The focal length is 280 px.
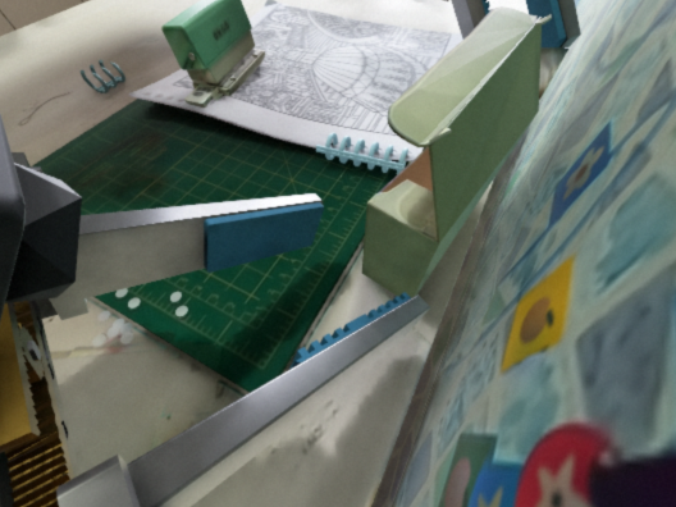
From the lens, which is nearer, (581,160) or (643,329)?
(643,329)

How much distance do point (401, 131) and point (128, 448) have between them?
0.484 ft

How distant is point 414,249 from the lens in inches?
4.01

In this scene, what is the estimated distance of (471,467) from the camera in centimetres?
5.6

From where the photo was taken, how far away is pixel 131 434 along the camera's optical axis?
107 mm

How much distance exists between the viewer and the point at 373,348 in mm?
71

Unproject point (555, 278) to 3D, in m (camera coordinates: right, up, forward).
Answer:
(0.049, -0.006, 0.062)

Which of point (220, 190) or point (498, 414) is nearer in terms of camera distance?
point (498, 414)

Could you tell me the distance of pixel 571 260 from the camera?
59 millimetres

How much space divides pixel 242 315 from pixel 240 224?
5.4 centimetres

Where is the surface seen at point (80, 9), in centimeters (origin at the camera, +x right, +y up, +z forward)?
(-29.7, 27.8, 35.6)

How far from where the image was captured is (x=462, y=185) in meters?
0.094

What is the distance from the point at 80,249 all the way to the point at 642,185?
0.119 metres

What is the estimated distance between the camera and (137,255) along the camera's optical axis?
82 mm

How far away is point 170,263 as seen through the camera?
0.091 metres

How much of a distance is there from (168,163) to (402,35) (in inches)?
9.94

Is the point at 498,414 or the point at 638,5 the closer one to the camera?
the point at 498,414

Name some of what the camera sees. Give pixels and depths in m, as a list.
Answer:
- mint green hole punch [214,37]: 0.209 m
- green cardboard box [418,208]: 0.101 m
- loose binding ring [100,90]: 0.248 m
